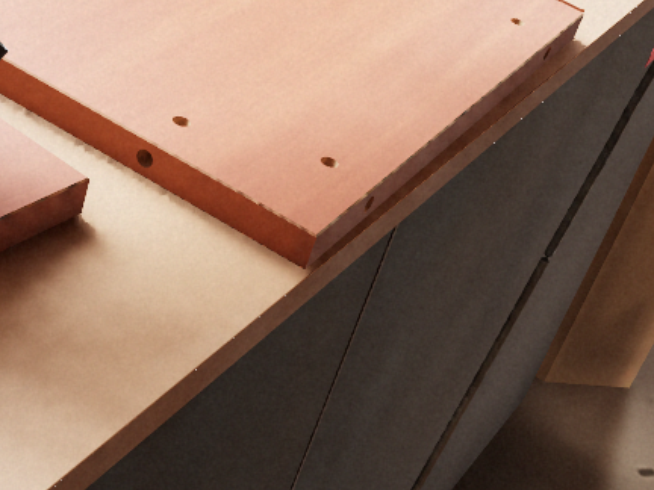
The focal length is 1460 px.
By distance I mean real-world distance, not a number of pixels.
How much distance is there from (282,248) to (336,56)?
0.152m

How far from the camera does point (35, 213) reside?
535mm

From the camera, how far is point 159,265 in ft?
1.815

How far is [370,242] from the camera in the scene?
0.634 metres

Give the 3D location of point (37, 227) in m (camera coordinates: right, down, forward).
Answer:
(-0.108, -0.007, 0.541)

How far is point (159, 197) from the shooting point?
1.936 ft

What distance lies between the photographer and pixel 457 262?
3.406 feet

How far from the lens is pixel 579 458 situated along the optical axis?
1.832 metres

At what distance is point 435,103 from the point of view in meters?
0.688

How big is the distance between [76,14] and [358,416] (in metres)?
0.438

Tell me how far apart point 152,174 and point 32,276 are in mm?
87

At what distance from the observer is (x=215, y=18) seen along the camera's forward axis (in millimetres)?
692

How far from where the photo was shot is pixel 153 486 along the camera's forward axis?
674mm

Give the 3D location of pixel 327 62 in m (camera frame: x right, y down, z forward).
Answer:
(0.000, -0.087, 0.690)

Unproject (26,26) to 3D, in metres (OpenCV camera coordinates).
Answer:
(-0.132, -0.096, 0.633)
